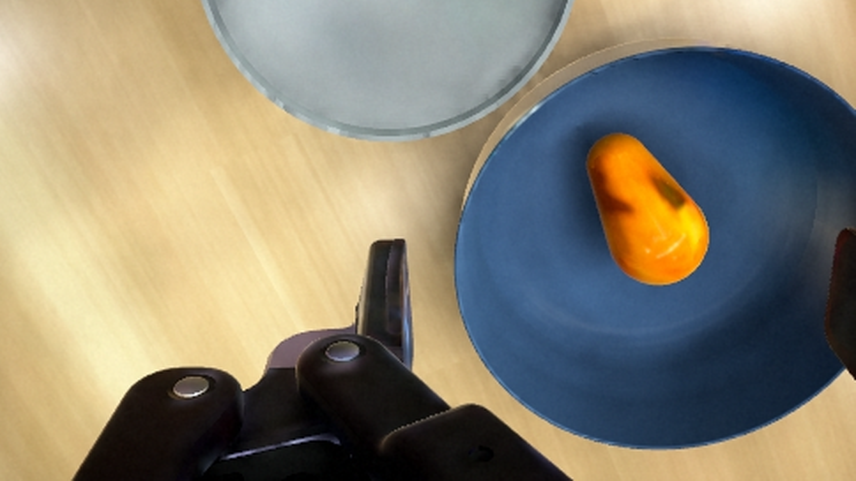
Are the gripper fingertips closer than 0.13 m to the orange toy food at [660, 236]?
Yes
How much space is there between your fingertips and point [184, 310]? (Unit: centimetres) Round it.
Measured from the fingertips, point [184, 310] is 18 cm away.
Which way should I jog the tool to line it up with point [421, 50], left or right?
The lateral correction needed for point [421, 50] is to the left.
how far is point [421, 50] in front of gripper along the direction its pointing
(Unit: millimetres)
Along where the gripper points, the separation between its tips and point [421, 50] is 28 mm.
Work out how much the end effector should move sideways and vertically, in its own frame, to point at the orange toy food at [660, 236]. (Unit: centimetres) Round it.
The alignment correction needed for the orange toy food at [660, 236] in the gripper's own frame is 3 cm to the right and 3 cm down.
